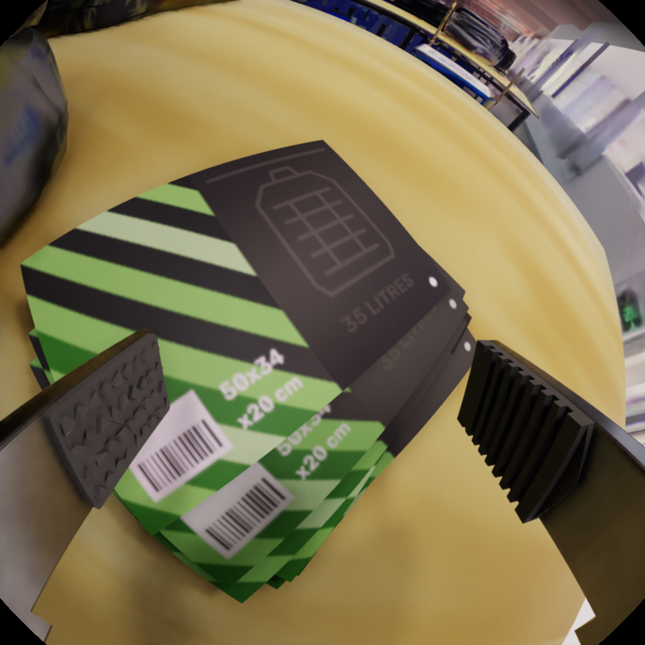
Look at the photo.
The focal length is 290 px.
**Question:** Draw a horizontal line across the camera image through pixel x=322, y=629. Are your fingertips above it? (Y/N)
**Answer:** Y

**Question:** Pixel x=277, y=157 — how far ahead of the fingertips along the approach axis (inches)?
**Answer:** 5

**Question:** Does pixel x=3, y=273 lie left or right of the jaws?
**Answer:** left

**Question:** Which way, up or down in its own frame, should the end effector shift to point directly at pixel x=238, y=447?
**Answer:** down

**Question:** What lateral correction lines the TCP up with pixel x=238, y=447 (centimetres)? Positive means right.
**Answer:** -3

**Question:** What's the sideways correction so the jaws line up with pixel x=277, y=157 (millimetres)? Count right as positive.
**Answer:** -25

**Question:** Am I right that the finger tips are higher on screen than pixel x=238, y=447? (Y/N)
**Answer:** Y

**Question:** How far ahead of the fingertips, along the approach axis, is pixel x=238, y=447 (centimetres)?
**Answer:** 2

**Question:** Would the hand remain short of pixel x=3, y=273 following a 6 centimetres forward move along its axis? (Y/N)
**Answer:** N

